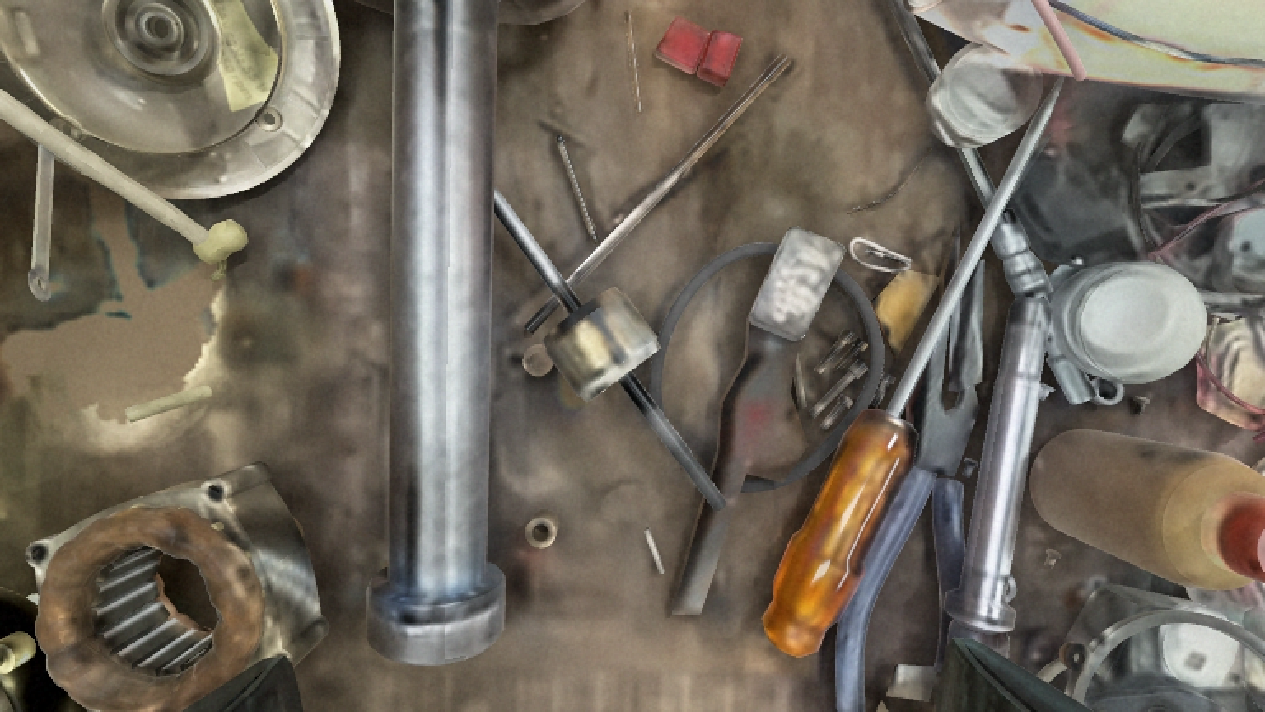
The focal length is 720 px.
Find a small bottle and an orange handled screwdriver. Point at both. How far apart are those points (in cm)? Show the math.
Small bottle: at (1152, 510), depth ≈ 22.9 cm
Orange handled screwdriver: at (877, 473), depth ≈ 27.3 cm
Difference in the image plane ≈ 7.3 cm
Depth difference = 27.3 - 22.9 = 4.4 cm
Total distance = sqrt(difference in the image plane^2 + depth difference^2) = sqrt(7.3^2 + 4.4^2) = 8.5 cm
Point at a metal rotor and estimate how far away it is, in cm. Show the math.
Location: (590, 328)
Edge pixels: (565, 379), (645, 320)
Span in pixels = sqrt((645 - 565)^2 + (379 - 320)^2) = 99 px
Physical span ≈ 3.7 cm
Distance = focal length * physical span / span in pixels = 720 * 3.7 / 99 = 26.9 cm
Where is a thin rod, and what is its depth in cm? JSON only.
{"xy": [766, 76], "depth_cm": 29.0}
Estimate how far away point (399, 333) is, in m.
0.249
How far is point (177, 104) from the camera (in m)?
0.272
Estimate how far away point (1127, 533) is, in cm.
23.9
